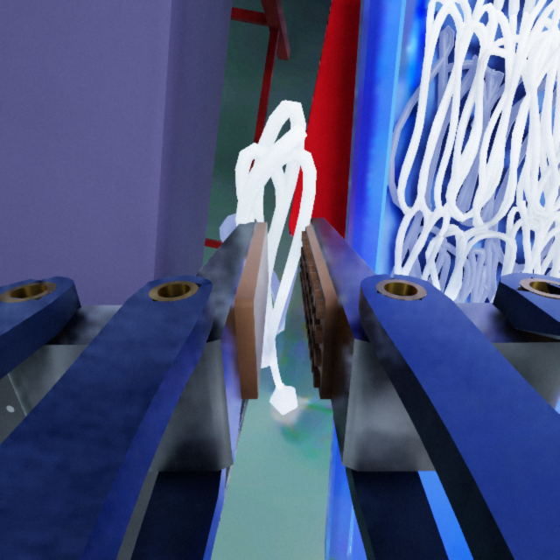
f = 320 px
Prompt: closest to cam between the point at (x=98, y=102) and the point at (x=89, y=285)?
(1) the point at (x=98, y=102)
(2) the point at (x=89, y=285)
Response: 1

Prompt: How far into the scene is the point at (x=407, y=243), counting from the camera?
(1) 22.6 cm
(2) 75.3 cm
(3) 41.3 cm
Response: 1

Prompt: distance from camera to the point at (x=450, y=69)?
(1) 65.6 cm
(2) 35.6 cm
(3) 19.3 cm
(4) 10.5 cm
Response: 3

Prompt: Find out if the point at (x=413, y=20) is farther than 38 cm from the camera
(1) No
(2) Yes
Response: 1

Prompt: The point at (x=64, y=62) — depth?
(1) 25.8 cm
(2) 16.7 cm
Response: 2

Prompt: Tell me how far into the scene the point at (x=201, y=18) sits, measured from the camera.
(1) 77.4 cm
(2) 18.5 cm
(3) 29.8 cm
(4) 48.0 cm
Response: 2

